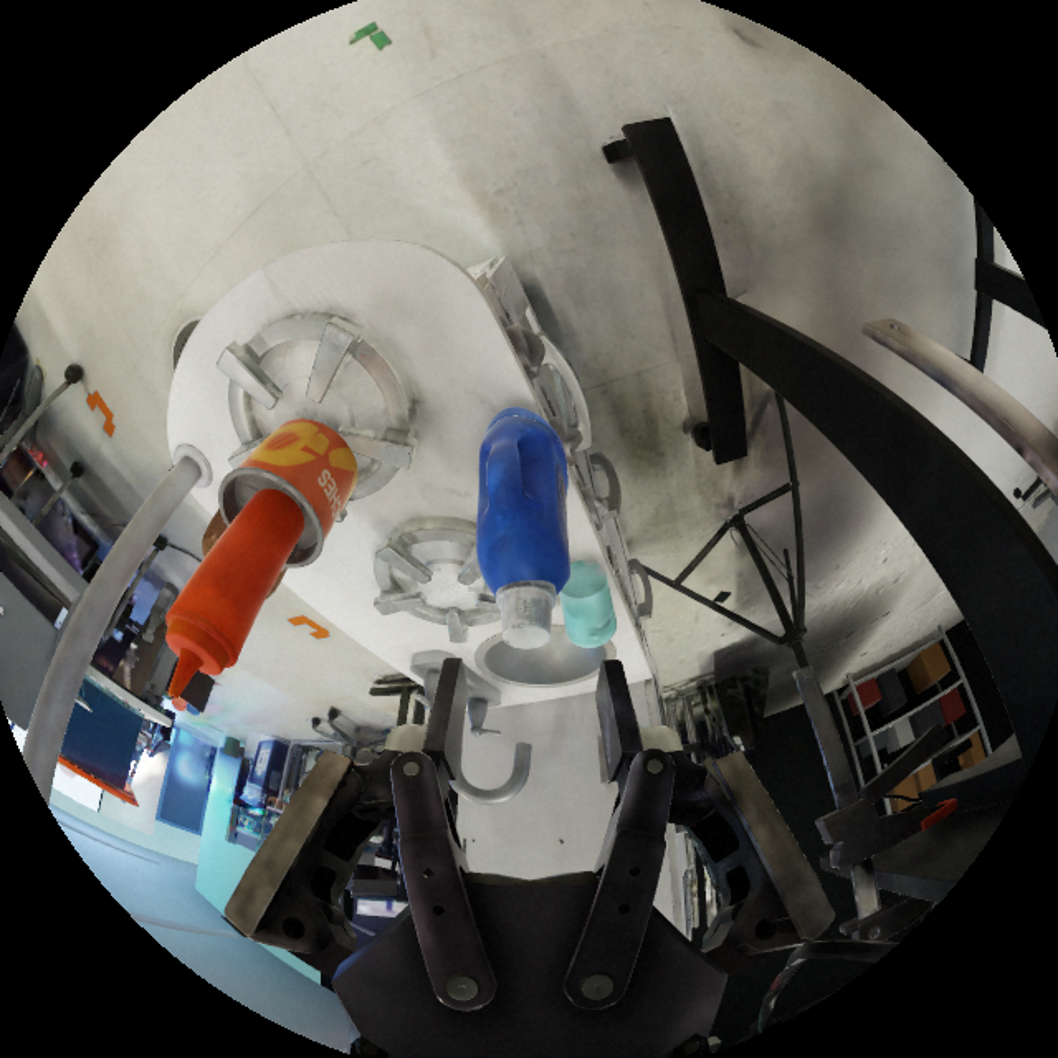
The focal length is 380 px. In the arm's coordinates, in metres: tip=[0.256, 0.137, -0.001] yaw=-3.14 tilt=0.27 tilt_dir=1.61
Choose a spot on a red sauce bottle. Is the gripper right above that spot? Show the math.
Red sauce bottle: at (252, 561)
Where the gripper would land: (532, 630)
Error right in the image ≈ -0.116 m
Error up in the image ≈ 0.026 m
Image right, in the arm's axes = (cos(yaw), sin(yaw)) = (cos(-3.14), sin(-3.14)) = (-1.000, -0.002)
Image up, in the arm's axes = (-sin(yaw), cos(yaw)) = (0.002, -1.000)
Move = error right × image right + error up × image up = -0.116 × (-1.000, -0.002) + 0.026 × (0.002, -1.000) = (0.116, -0.026) m
New position = tip + move = (0.256, 0.137) + (0.116, -0.026) = (0.372, 0.111) m
Distance to move = √(0.116² + (-0.026)²) = 0.119 m
Lined up (within 0.02 m)? 0.119 ≥ 0.02, so no
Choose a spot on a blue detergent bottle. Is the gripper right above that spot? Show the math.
Blue detergent bottle: at (528, 478)
Where the gripper would land: (532, 630)
Error right in the image ≈ -0.001 m
Error up in the image ≈ 0.020 m
Image right, in the arm's axes = (cos(yaw), sin(yaw)) = (cos(-3.14), sin(-3.14)) = (-1.000, -0.002)
Image up, in the arm's axes = (-sin(yaw), cos(yaw)) = (0.002, -1.000)
Move = error right × image right + error up × image up = -0.001 × (-1.000, -0.002) + 0.020 × (0.002, -1.000) = (0.001, -0.020) m
New position = tip + move = (0.256, 0.137) + (0.001, -0.020) = (0.257, 0.117) m
Distance to move = √(0.001² + (-0.020)²) = 0.02002 m
Lined up (within 0.02 m)? 0.02002 ≥ 0.02, so no
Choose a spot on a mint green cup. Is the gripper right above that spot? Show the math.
Mint green cup: at (581, 594)
Where the gripper would land: (532, 630)
Error right in the image ≈ 0.039 m
Error up in the image ≈ -0.104 m (measured parallel to the ground, though from here the point appears above the landing spot)
Image right, in the arm's axes = (cos(yaw), sin(yaw)) = (cos(-3.14), sin(-3.14)) = (-1.000, -0.002)
Image up, in the arm's axes = (-sin(yaw), cos(yaw)) = (0.002, -1.000)
Move = error right × image right + error up × image up = 0.039 × (-1.000, -0.002) + (-0.104) × (0.002, -1.000) = (-0.039, 0.104) m
New position = tip + move = (0.256, 0.137) + (-0.039, 0.104) = (0.217, 0.241) m
Distance to move = √((-0.039)² + 0.104²) = 0.111 m
Lined up (within 0.02 m)? 0.111 ≥ 0.02, so no
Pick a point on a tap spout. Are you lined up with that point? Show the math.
Tap spout: at (465, 791)
Where the gripper would land: (532, 630)
Error right in the image ≈ -0.072 m
Error up in the image ≈ -0.328 m
Image right, in the arm's axes = (cos(yaw), sin(yaw)) = (cos(-3.14), sin(-3.14)) = (-1.000, -0.002)
Image up, in the arm's axes = (-sin(yaw), cos(yaw)) = (0.002, -1.000)
Move = error right × image right + error up × image up = -0.072 × (-1.000, -0.002) + (-0.328) × (0.002, -1.000) = (0.071, 0.328) m
New position = tip + move = (0.256, 0.137) + (0.071, 0.328) = (0.327, 0.465) m
Distance to move = √(0.071² + 0.328²) = 0.336 m
Lined up (within 0.02 m)? 0.336 ≥ 0.02, so no
